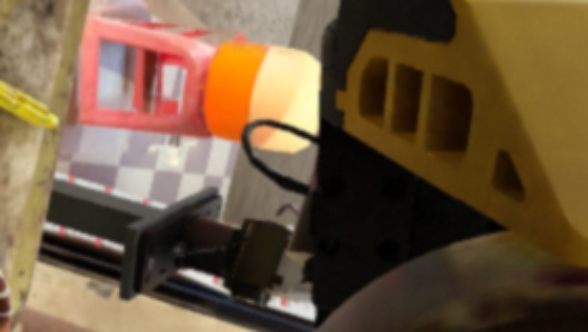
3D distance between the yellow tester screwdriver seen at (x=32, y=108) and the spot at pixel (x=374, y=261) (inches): 11.8
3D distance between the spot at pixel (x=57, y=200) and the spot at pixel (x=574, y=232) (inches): 27.5
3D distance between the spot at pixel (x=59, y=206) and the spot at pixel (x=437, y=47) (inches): 26.6
